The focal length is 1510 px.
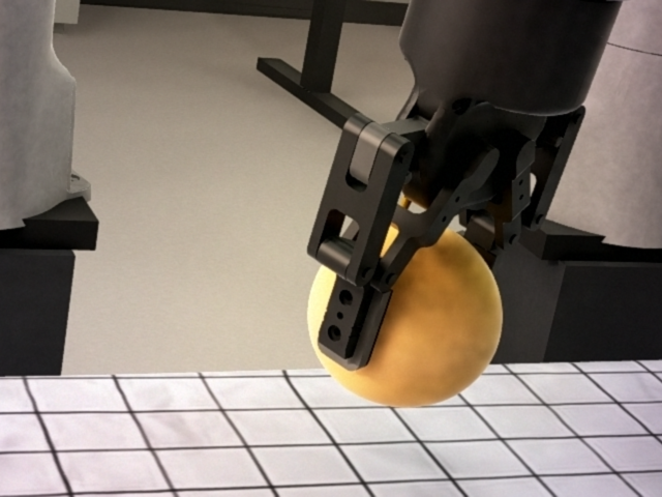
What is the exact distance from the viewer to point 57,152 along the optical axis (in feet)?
3.14

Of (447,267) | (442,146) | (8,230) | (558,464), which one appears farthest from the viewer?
(8,230)

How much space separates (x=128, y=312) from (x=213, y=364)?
22.0 centimetres

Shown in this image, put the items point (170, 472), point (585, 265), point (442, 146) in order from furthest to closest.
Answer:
1. point (585, 265)
2. point (170, 472)
3. point (442, 146)

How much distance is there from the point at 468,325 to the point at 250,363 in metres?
1.83

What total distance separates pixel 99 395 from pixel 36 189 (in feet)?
0.72

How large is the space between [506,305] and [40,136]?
15.95 inches

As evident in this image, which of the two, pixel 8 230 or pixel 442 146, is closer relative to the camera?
pixel 442 146

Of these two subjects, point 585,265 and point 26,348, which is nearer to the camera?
point 26,348

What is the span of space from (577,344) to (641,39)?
0.744ft

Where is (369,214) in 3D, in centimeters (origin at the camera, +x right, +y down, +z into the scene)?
(1.4, -1.2, 54.0)

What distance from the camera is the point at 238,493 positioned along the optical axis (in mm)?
696

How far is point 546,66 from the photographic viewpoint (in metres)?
0.54

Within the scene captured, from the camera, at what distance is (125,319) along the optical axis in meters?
2.49

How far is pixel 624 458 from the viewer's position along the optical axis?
0.80 m

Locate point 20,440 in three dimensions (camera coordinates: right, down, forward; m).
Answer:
(-0.146, 0.090, 0.707)

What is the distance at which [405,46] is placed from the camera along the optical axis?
56.2 cm

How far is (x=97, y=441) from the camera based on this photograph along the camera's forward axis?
71.9 centimetres

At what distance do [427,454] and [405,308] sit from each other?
0.20 meters

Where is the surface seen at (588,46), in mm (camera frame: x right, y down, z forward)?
(93, -73, 545)

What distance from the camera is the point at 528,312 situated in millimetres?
1135

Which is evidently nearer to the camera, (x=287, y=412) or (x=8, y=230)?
(x=287, y=412)

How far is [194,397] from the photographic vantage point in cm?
78.2
